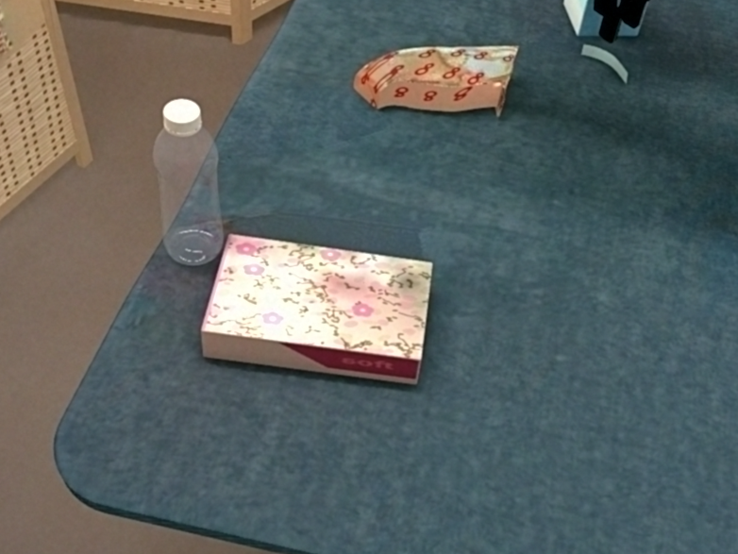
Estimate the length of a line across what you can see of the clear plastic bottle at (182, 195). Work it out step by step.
Real size ~ 5.0 cm
Edges: (160, 197), (217, 193)
Apparent size = sqrt((217 - 160)**2 + (197 - 193)**2) = 57 px
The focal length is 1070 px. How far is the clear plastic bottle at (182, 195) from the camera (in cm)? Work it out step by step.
Depth = focal length * real size / apparent size = 1070 * 5.0 / 57 = 93.9 cm
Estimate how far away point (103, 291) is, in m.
1.89
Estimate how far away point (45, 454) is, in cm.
167.2
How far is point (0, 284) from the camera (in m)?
1.86
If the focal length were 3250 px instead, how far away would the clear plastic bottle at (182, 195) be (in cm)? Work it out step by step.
Depth = focal length * real size / apparent size = 3250 * 5.0 / 57 = 285.1 cm
